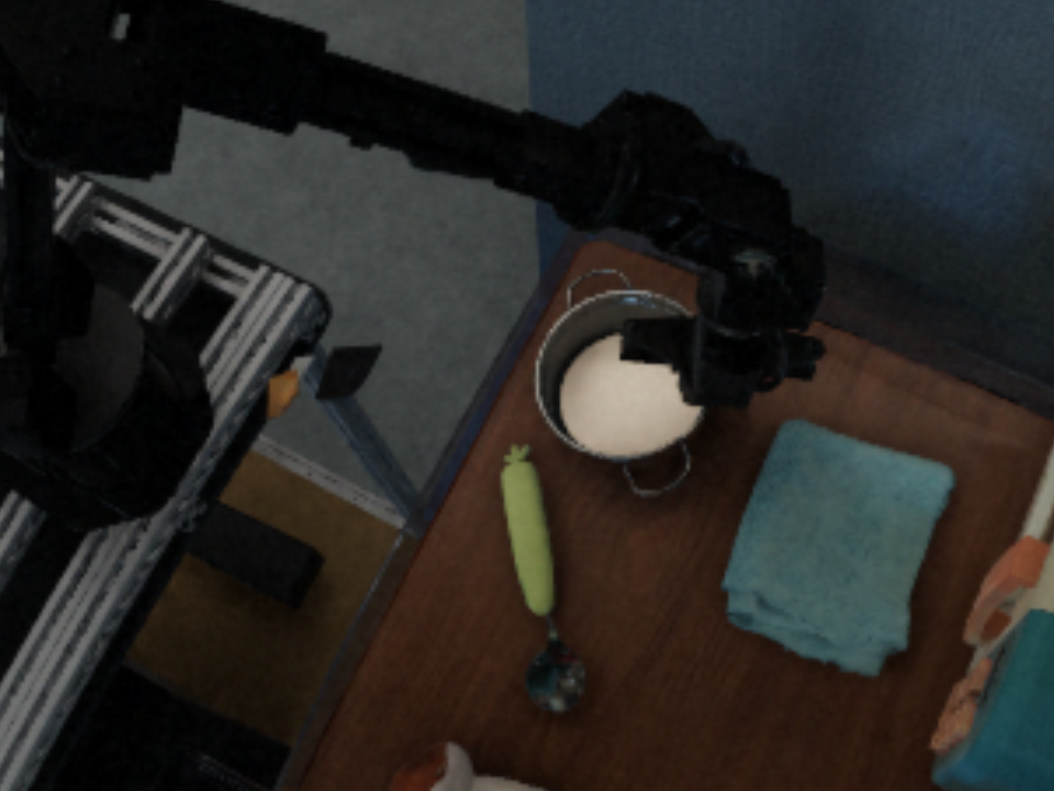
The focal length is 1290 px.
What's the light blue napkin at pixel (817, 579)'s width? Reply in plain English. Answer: roughly 3.8 inches
